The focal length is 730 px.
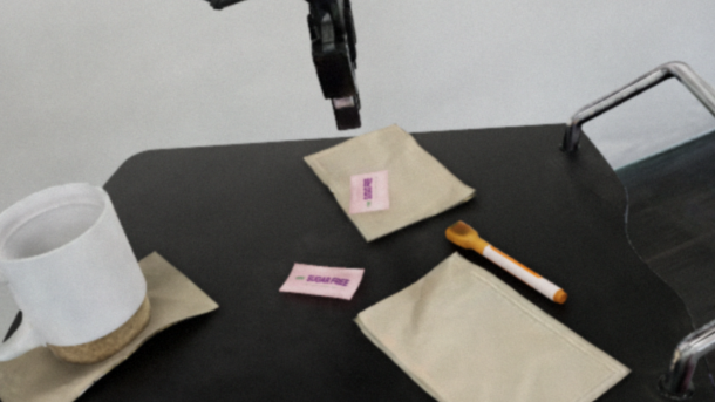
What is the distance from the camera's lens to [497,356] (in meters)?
0.494

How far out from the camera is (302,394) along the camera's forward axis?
1.635ft

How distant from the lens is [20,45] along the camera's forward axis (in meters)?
1.309

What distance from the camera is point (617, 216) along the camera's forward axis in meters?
0.595

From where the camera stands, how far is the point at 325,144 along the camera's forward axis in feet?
2.509

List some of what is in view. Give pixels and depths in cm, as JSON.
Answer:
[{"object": "pink packet", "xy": [315, 281], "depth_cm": 58.5}, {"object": "beige rectangle", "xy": [423, 189], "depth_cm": 66.6}, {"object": "white mug", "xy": [45, 251], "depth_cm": 56.2}, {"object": "orange marker", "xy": [494, 253], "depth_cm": 56.7}, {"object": "pink sweetener sachet", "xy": [373, 185], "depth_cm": 67.8}]

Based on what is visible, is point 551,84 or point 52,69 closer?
point 52,69

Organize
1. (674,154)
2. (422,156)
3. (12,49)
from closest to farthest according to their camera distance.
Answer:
(422,156), (12,49), (674,154)

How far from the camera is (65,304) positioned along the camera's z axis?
19.85 inches

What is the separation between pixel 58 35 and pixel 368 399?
1.093 m

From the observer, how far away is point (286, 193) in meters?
0.701

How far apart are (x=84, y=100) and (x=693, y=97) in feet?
5.386

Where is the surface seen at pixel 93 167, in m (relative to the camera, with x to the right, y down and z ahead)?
(-0.534, -0.069, 1.478)

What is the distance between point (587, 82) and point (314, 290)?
1.514 m

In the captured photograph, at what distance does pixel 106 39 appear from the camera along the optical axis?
53.65 inches

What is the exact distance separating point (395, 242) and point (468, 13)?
115.0 centimetres

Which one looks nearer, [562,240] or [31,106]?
[562,240]

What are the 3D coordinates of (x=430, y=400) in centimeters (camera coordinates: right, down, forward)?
(4.8, 13.0, 47.7)
